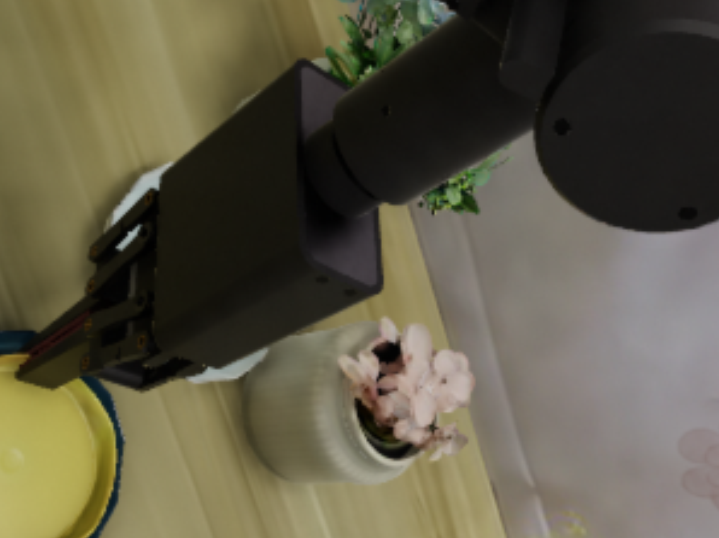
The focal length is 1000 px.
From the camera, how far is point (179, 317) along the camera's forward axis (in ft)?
1.31

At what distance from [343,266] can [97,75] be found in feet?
1.00

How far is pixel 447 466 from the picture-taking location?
78.8 centimetres

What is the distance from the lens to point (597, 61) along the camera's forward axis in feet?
0.76

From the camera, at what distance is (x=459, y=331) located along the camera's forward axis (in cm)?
81.2

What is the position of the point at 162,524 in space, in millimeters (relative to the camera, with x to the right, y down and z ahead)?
(-121, 157, 595)

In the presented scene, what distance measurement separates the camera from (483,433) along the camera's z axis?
829mm

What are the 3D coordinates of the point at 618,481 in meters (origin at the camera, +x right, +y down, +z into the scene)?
(0.201, 0.165, 0.762)

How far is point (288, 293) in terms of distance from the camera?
1.220 ft

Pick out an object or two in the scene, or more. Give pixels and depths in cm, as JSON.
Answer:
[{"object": "yellow saucer", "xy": [20, 488], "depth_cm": 50.9}, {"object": "cream pot", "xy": [382, 411], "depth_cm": 58.0}]

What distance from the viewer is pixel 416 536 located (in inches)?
29.60

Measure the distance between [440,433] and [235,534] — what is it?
5.99 inches

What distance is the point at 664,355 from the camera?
27.88 inches
